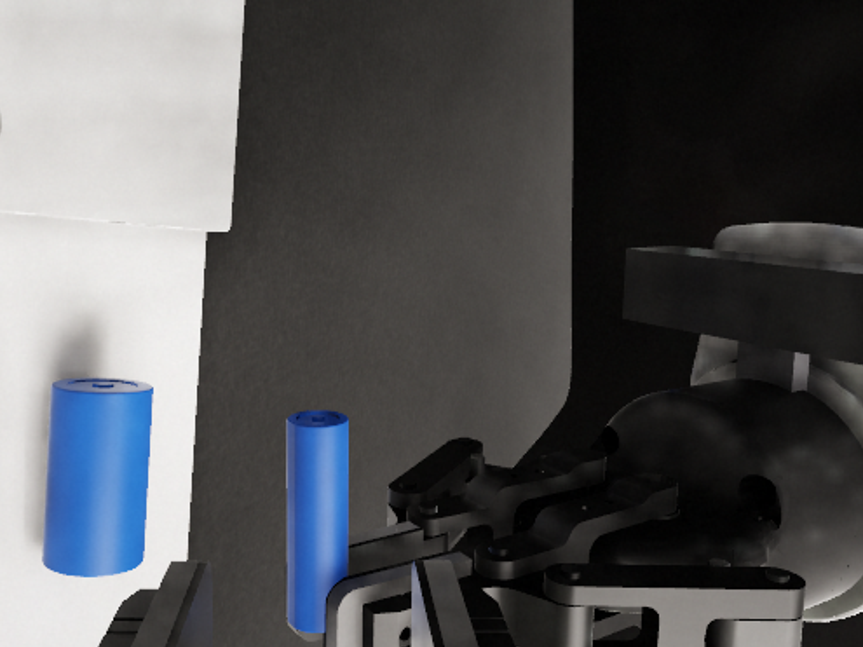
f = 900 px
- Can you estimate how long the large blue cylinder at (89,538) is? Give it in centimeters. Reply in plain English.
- Estimated 6.2 cm.
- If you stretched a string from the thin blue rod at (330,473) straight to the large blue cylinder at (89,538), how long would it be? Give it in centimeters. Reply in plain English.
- Roughly 11.5 cm.
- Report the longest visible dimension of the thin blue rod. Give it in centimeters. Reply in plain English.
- Roughly 5.1 cm at its longest.
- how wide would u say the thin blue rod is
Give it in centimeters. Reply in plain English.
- 1.4 cm or so.
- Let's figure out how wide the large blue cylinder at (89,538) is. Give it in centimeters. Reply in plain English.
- About 3.2 cm across.
